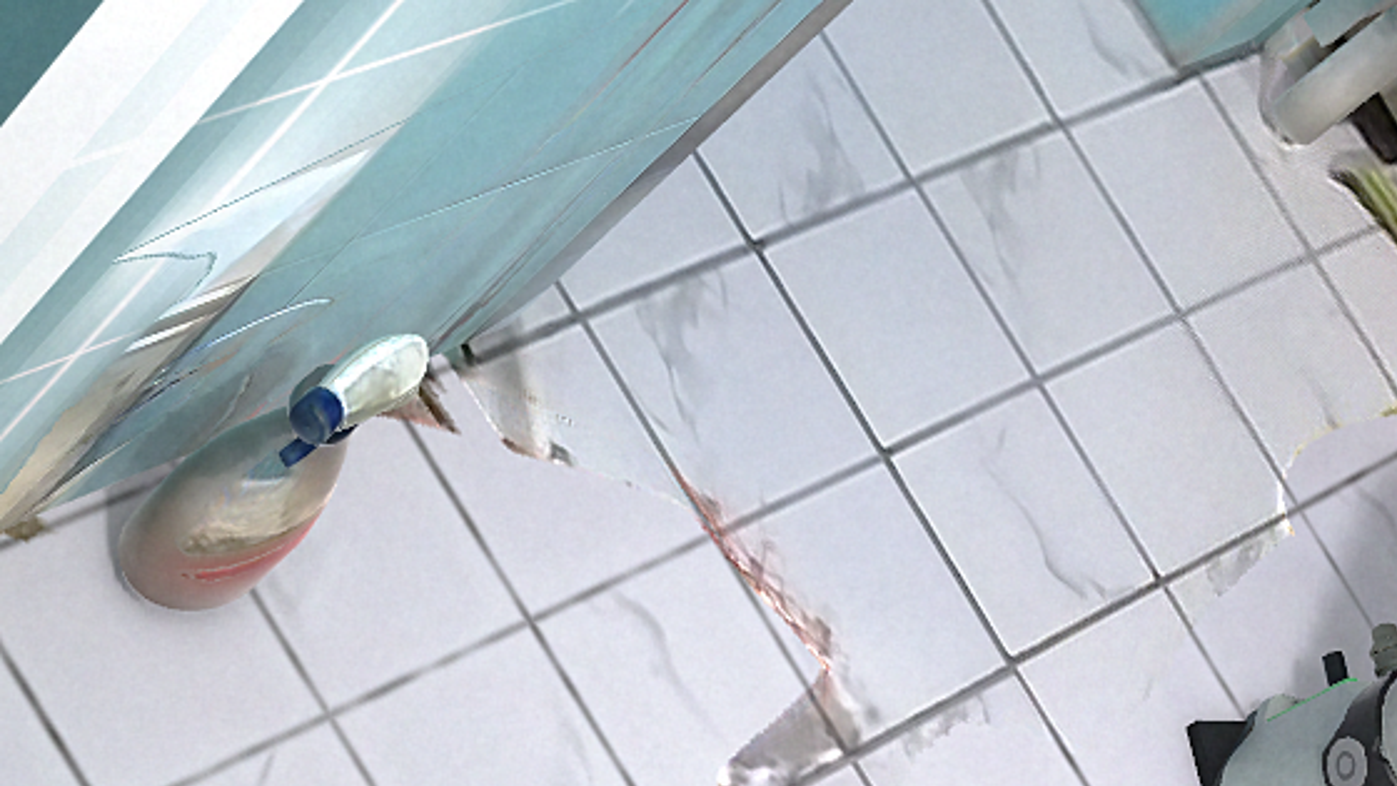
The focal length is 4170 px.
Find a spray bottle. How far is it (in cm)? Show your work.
Position in the image: (218, 542)
Edges: (186, 456), (285, 556)
Span in the image = √((285 − 186)² + (556 − 456)²) = 141 px
Actual span ≈ 7.1 cm
Depth = focal length × actual span ÷ span in the image = 4170 × 7.1 ÷ 141 = 210.0 cm
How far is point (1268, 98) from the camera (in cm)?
289.8
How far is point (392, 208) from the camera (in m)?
1.990
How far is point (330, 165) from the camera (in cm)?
185.5
